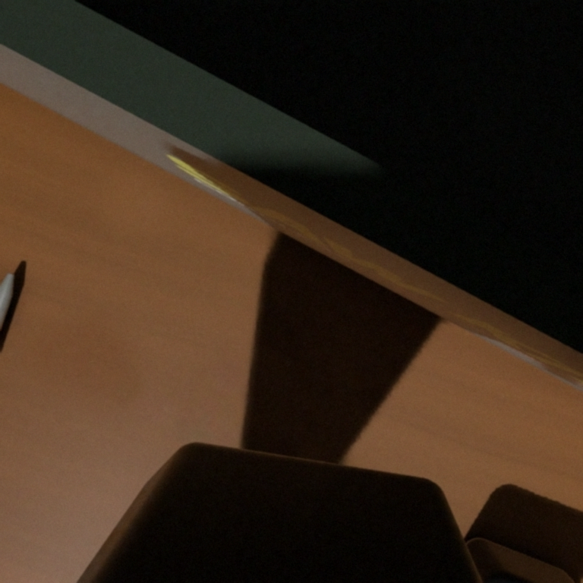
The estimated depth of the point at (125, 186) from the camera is 217 millimetres.
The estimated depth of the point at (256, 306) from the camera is 220 millimetres.
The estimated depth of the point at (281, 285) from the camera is 219 millimetres.
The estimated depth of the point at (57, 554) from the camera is 223 millimetres.
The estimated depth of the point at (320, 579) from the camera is 94 millimetres.
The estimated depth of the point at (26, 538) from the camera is 222 millimetres.
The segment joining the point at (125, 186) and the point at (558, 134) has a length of 143 millimetres.
